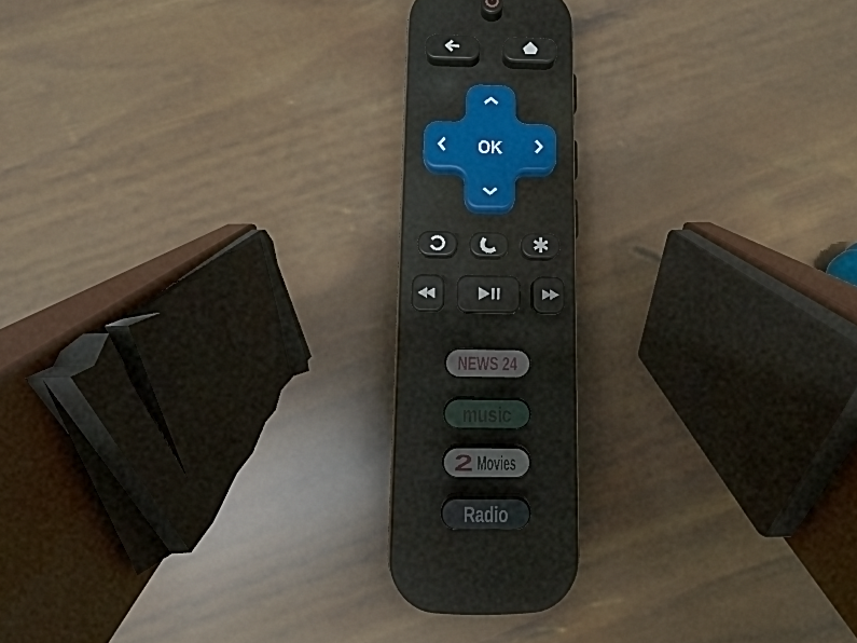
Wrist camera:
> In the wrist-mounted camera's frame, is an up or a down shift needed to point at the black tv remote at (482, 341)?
down
